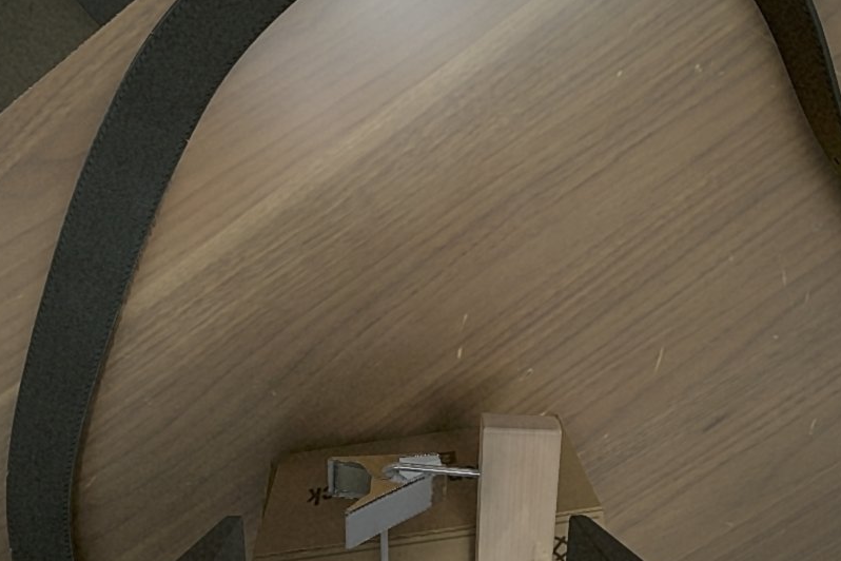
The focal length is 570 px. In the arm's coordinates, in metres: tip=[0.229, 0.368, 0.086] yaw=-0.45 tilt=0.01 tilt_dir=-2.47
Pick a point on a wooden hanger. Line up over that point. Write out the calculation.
Wooden hanger: pixel (396, 490)
Spot straight below the gripper: (397, 254)
Gap right in the picture ~ -0.001 m
Gap up in the picture ~ -0.064 m
Picture right, in the arm's axes = (cos(yaw), sin(yaw)) = (cos(-0.45), sin(-0.45)) = (0.900, -0.435)
Picture up, in the arm's axes = (-sin(yaw), cos(yaw)) = (0.435, 0.900)
Move = gap right * picture right + gap up * picture up = -0.001 * (0.900, -0.435) + (-0.064) * (0.435, 0.900) = (-0.029, -0.057) m
Goal = tip + move = (0.229, 0.368) + (-0.029, -0.057) = (0.200, 0.311) m
Distance to move = sqrt((-0.029)**2 + (-0.057)**2) = 0.064 m
Lined up before the move (within 0.02 m)? 0.064 >= 0.02, so no
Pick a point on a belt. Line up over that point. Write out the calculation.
Belt: pixel (89, 257)
Spot straight below the gripper: (397, 254)
Gap right in the picture ~ -0.140 m
Gap up in the picture ~ 0.002 m
Picture right, in the arm's axes = (cos(yaw), sin(yaw)) = (cos(-0.45), sin(-0.45)) = (0.900, -0.435)
Picture up, in the arm's axes = (-sin(yaw), cos(yaw)) = (0.435, 0.900)
Move = gap right * picture right + gap up * picture up = -0.140 * (0.900, -0.435) + 0.002 * (0.435, 0.900) = (-0.125, 0.063) m
Goal = tip + move = (0.229, 0.368) + (-0.125, 0.063) = (0.104, 0.431) m
Distance to move = sqrt((-0.125)**2 + 0.063**2) = 0.140 m
Lined up before the move (within 0.02 m)? 0.140 >= 0.02, so no
